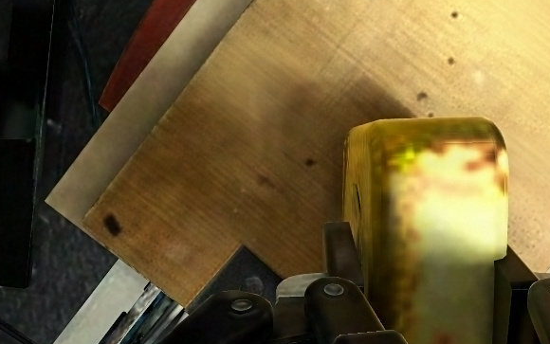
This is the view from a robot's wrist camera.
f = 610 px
What is the depth value of the spot at x=214, y=149 (inches)?
Answer: 8.4 in
From the camera's point of view, is the spot at x=403, y=239 more than 2 in away?
Answer: Yes
How far is the spot at x=475, y=45 from me, looking through this camera (inches)?
Answer: 8.2 in
Tell me the distance between the camera and the spot at x=337, y=310. (in inches)
Answer: 4.5 in
Given the spot at x=71, y=155 and the spot at x=172, y=15, return the one farther from the camera.
Answer: The spot at x=71, y=155
what is distance of the spot at x=254, y=241 to the camera
(in inches)
Answer: 8.4 in
